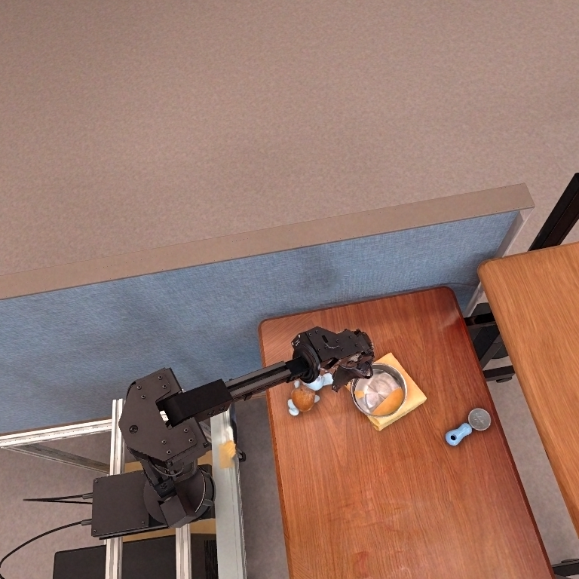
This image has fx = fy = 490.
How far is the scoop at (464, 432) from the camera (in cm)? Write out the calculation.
Actual size: about 8.5 cm
Opposite edges: (451, 444), (487, 412)
Size in pixels = sqrt((487 - 451)^2 + (444 - 412)^2) = 48 px
Distance = focal length * actual size / size in pixels = 490 * 8.5 / 48 = 86.8 cm
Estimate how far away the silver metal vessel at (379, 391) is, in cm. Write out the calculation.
Actual size: about 9.8 cm
Opposite edges: (358, 409), (401, 374)
Size in pixels = sqrt((401 - 358)^2 + (409 - 374)^2) = 55 px
Distance = focal length * actual size / size in pixels = 490 * 9.8 / 55 = 87.3 cm
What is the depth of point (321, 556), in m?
0.787
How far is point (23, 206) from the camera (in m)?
2.033
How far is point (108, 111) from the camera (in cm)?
221.8
